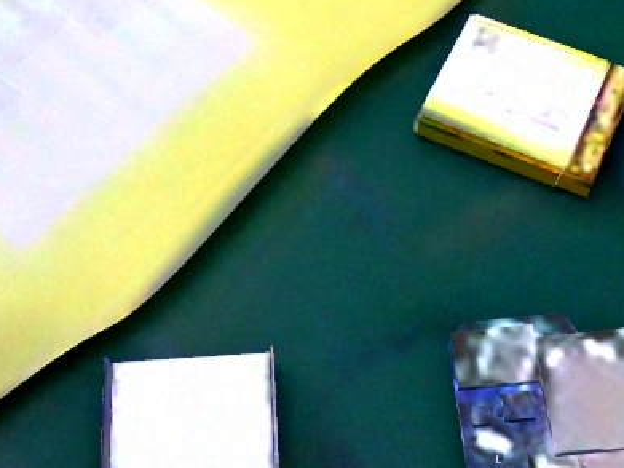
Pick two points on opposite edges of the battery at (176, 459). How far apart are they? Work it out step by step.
Physical span: about 2.7 cm
Edge pixels: (100, 463), (277, 455)
Apparent span = sqrt((277 - 100)^2 + (463 - 455)^2) = 177 px
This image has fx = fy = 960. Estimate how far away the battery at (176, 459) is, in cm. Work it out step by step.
Depth = focal length * physical span / apparent span = 960 * 2.7 / 177 = 14.6 cm
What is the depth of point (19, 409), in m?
0.158
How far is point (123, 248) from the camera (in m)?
0.166
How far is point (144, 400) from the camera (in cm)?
15.3
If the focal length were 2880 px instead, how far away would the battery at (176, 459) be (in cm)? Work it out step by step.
Depth = focal length * physical span / apparent span = 2880 * 2.7 / 177 = 43.9 cm
